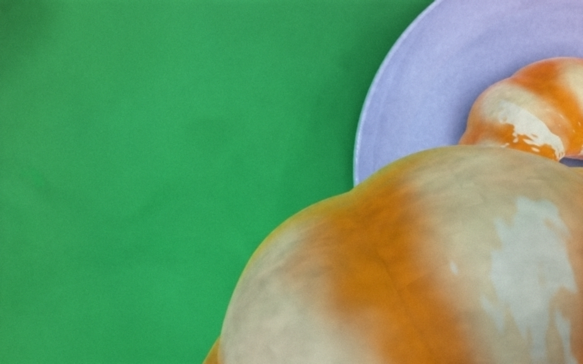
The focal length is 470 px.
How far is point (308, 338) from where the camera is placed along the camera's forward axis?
0.203 ft

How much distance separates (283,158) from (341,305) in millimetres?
197

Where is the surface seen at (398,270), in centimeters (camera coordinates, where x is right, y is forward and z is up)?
(1.4, 6.3, -1.2)

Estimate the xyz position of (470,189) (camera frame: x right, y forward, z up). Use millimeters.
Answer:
(25, 65, -1)

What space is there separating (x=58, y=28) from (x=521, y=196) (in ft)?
0.891

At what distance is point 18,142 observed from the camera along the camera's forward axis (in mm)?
266

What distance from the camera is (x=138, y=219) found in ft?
0.863

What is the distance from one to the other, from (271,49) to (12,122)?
15.2 cm

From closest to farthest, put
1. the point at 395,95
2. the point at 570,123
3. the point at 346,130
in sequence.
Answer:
the point at 570,123 < the point at 395,95 < the point at 346,130

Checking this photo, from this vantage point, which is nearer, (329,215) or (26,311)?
(329,215)

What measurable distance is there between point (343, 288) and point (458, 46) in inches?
8.29

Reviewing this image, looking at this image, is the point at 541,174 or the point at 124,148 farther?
the point at 124,148

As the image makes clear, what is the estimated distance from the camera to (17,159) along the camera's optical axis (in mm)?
266

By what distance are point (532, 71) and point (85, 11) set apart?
0.234m

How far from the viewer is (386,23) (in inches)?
9.98

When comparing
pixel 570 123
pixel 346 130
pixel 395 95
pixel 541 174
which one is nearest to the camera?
pixel 541 174

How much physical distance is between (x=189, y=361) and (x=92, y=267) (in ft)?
0.251

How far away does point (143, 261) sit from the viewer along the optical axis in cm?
26.6

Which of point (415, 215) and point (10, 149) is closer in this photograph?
point (415, 215)

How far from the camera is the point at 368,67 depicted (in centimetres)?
25.5

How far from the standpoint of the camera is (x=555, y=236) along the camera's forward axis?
5.8cm

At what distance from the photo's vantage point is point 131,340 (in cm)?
26.8

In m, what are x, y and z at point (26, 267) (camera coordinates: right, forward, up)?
(-0.150, 0.266, -0.048)
